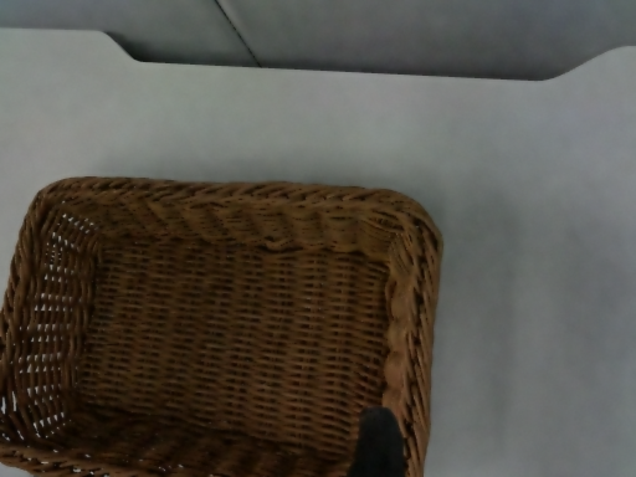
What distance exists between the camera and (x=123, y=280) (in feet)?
1.334

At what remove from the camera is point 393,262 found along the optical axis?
335mm

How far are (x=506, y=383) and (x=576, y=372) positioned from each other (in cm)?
4.3

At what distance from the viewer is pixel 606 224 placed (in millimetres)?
337

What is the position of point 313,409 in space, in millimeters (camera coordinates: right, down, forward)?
(-3, 114, 349)

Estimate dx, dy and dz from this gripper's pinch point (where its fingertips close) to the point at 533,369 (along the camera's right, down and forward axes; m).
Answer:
(0.092, 0.038, 0.215)

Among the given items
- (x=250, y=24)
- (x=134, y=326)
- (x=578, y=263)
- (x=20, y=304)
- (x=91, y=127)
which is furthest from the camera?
(x=91, y=127)

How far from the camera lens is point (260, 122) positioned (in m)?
0.418

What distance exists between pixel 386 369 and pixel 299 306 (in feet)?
0.243

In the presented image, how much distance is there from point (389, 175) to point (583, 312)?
0.157 m

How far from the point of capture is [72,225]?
0.392 meters

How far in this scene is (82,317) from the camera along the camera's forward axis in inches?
15.96

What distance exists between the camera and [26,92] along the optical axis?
19.23 inches

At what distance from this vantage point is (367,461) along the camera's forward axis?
8.9 cm

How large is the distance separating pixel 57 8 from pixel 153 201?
240mm

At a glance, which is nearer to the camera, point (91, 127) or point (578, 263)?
point (578, 263)

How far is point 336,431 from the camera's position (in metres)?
0.337

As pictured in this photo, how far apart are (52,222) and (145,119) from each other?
0.391ft

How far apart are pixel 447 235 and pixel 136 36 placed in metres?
0.343

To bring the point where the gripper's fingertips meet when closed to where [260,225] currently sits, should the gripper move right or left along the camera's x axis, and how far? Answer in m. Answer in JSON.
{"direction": "left", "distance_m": 0.084}

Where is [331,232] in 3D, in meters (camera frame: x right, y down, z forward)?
(0.009, -0.004, 0.349)

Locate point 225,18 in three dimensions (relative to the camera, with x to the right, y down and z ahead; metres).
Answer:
(-0.076, -0.181, 0.427)

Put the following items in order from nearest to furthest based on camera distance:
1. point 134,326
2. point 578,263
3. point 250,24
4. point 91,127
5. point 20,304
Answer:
point 578,263, point 20,304, point 134,326, point 250,24, point 91,127

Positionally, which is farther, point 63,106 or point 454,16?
point 63,106

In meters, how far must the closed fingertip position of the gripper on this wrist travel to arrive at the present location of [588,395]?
0.243

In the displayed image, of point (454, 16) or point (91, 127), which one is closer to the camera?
point (454, 16)

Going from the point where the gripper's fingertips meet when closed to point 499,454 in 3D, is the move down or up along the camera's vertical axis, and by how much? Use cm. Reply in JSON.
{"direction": "down", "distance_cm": 8.9}
